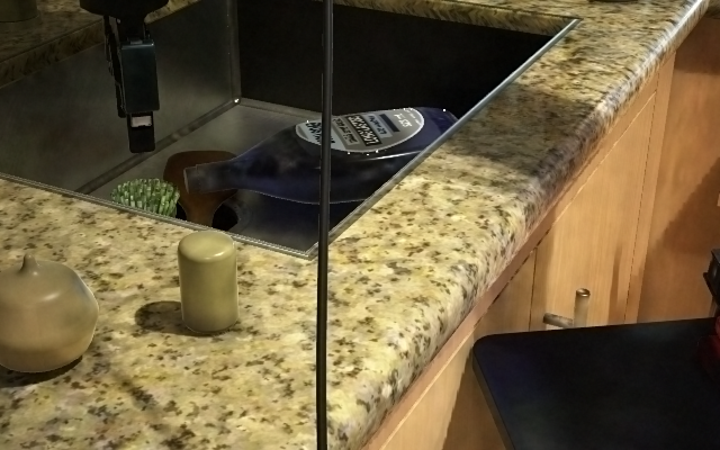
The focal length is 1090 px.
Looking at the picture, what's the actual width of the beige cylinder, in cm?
Something like 2.9 centimetres.

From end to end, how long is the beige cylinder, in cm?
About 5.3 centimetres, I think.

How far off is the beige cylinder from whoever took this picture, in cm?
54.4 centimetres or so.

